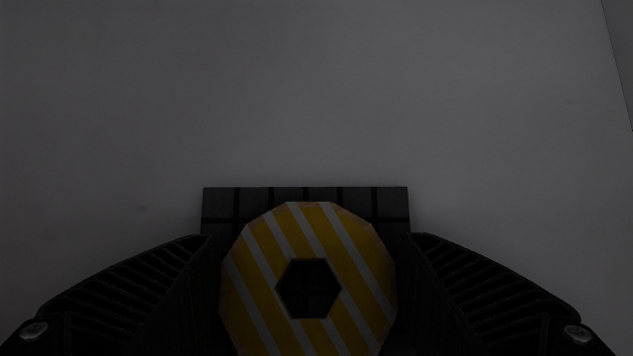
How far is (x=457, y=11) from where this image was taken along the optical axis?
171mm

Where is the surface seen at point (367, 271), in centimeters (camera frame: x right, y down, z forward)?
(1.6, 2.9, 12.8)

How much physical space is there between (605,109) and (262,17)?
0.455 feet

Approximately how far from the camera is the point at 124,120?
0.157 meters

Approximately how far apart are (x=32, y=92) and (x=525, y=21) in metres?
0.197

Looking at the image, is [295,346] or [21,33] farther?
[21,33]

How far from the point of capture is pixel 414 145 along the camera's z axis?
0.509ft

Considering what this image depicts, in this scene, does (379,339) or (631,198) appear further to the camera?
(631,198)

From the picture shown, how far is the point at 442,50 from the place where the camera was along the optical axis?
166 mm

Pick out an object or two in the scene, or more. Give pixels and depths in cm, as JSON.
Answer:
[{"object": "ring", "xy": [365, 305], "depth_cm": 12.5}]

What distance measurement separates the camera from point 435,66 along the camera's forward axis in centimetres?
16.4

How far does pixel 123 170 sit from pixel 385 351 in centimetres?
11.0

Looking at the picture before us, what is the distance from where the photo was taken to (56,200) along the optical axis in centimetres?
14.9

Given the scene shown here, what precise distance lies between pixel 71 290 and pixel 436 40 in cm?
15.1

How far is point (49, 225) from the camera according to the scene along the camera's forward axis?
0.146m

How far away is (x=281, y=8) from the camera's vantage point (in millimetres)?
172

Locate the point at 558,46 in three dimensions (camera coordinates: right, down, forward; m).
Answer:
(0.097, -0.052, 0.167)

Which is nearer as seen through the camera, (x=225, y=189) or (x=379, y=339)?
(x=379, y=339)
